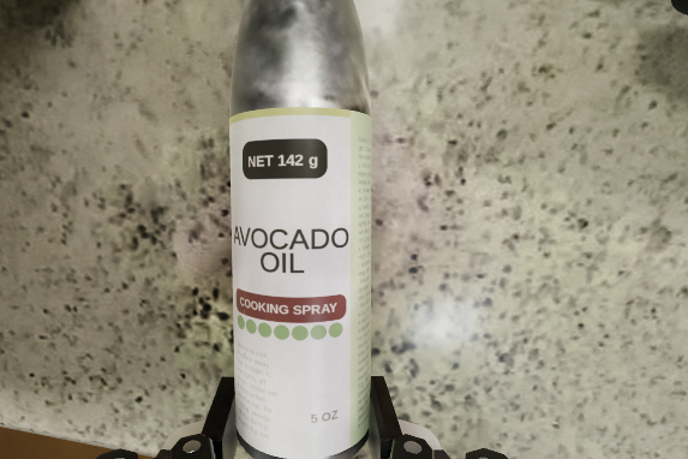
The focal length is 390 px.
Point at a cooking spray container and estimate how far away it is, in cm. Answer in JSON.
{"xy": [294, 13], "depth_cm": 12.0}
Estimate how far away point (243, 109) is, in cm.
12.6
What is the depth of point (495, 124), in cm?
16.9
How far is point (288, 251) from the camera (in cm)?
12.2
